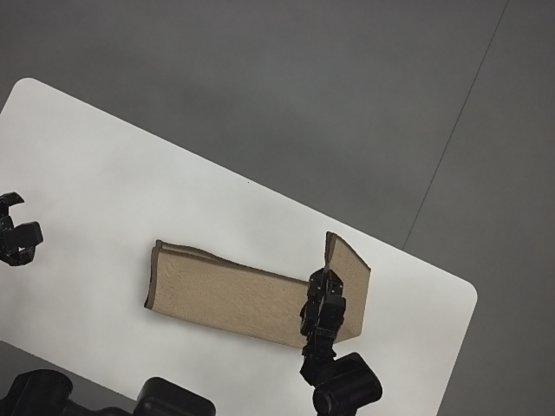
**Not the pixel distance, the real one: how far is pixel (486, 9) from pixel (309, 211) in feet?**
around 4.8 feet

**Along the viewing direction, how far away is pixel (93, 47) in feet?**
around 17.9 feet

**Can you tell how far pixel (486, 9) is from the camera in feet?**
around 19.1 feet

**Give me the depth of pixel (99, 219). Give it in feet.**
around 14.6 feet

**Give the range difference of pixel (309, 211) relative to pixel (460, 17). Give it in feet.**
around -3.9 feet

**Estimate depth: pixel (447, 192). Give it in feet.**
around 18.3 feet

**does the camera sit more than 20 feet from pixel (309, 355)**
no

